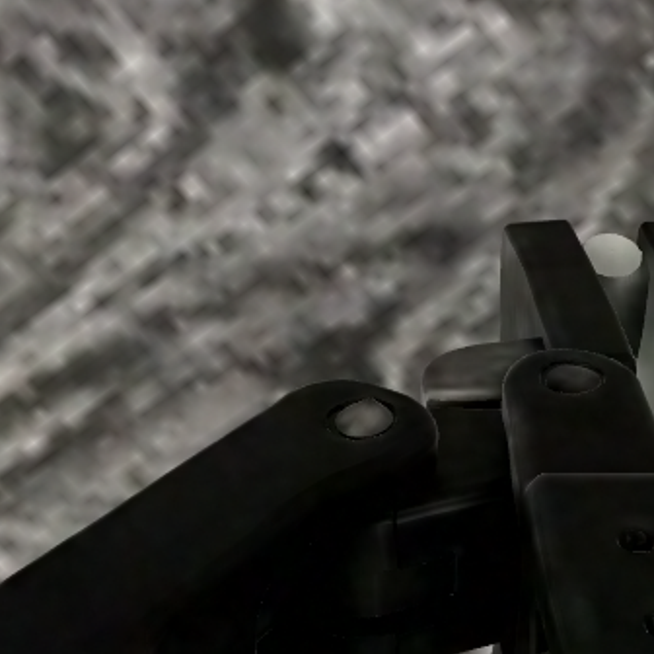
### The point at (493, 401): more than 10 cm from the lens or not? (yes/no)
Yes

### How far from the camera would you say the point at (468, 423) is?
12.8 cm

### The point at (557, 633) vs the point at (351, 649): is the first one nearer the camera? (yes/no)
Yes

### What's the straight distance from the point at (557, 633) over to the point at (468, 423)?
4.1 cm

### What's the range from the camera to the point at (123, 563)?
9.9 cm

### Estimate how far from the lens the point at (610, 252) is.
15.8 cm

